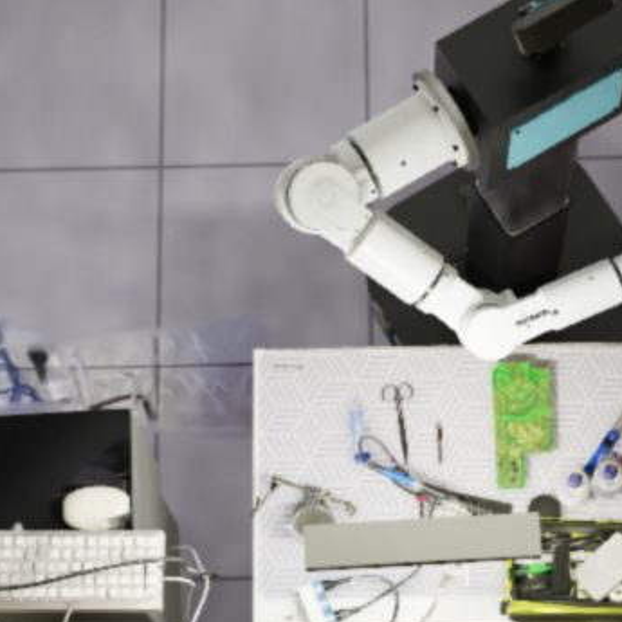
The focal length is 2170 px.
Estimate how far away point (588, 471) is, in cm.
376.1
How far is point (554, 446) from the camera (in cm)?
377.7
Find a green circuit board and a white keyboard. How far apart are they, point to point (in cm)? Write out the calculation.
Green circuit board: at (516, 392), depth ~ 376.4 cm
White keyboard: at (47, 559), depth ~ 364.8 cm
Gap in the image plane ~ 84.2 cm
Depth gap = 376.4 - 364.8 = 11.6 cm
Distance = sqrt(gap in the image plane**2 + depth gap**2) = sqrt(84.2**2 + 11.6**2) = 85.0 cm
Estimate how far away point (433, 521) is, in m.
3.005
